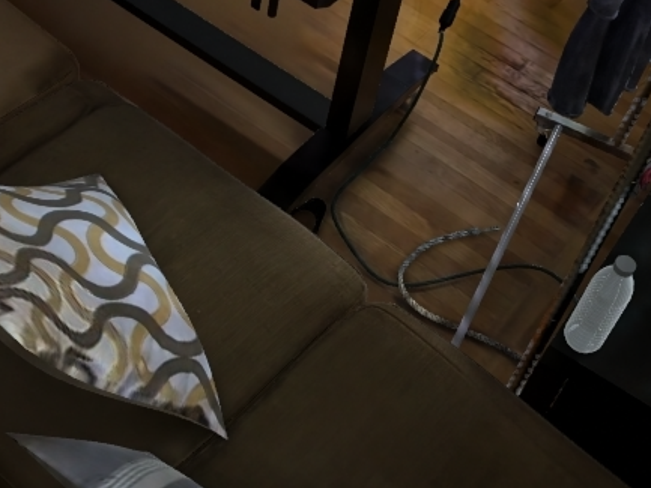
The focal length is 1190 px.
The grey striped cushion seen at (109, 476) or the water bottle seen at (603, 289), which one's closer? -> The grey striped cushion is nearer.
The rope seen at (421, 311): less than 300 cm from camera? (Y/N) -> Y
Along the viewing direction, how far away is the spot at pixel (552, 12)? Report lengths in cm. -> The camera is 297 cm from the spot at pixel (552, 12).
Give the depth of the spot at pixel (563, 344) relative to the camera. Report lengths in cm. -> Roughly 181 cm from the viewpoint.
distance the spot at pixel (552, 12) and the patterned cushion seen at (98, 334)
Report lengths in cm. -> I get 184 cm.
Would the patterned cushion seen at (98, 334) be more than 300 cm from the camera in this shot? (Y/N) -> N
